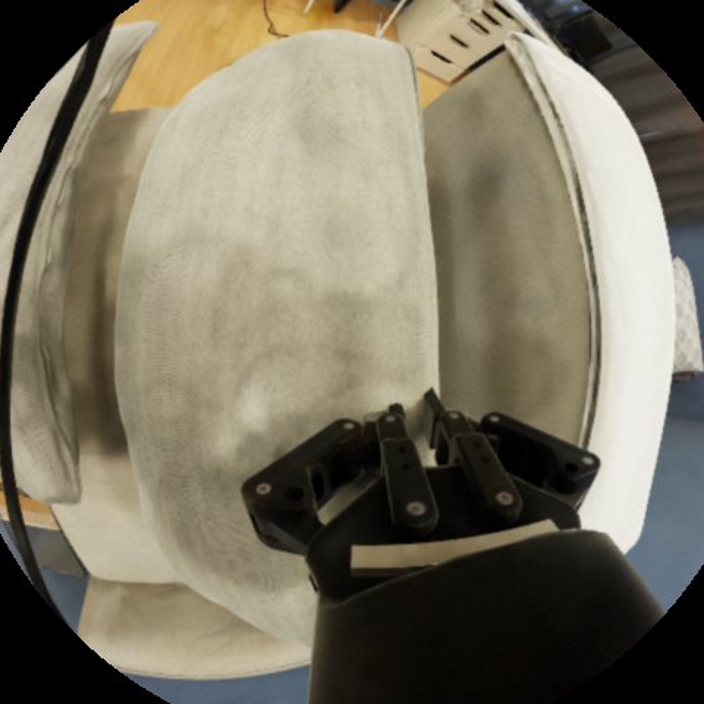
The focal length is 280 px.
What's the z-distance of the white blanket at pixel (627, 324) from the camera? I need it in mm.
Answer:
205 mm
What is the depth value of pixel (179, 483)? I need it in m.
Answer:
0.144 m
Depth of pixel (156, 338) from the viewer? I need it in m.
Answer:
0.153 m
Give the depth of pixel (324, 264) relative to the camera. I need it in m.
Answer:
0.139 m
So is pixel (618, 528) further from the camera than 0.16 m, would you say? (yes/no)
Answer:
yes
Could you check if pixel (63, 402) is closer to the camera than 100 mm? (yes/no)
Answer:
no
